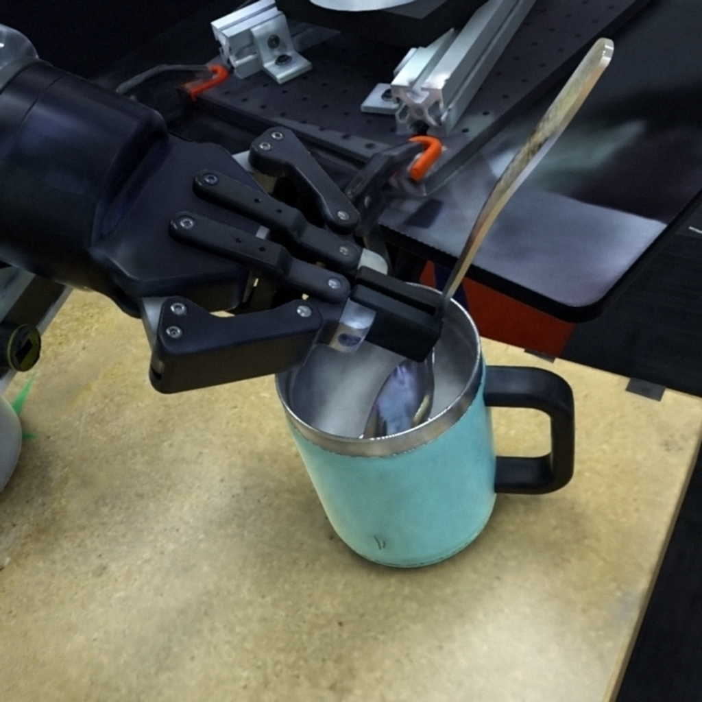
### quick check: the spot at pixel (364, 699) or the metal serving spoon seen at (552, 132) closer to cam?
the metal serving spoon seen at (552, 132)

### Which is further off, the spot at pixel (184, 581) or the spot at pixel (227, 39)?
the spot at pixel (227, 39)

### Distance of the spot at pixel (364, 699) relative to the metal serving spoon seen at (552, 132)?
254mm

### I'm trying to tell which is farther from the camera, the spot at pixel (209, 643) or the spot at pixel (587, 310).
the spot at pixel (587, 310)

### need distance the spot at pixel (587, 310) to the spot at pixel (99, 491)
306mm

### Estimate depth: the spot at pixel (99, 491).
453mm

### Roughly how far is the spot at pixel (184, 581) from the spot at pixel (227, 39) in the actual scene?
477mm

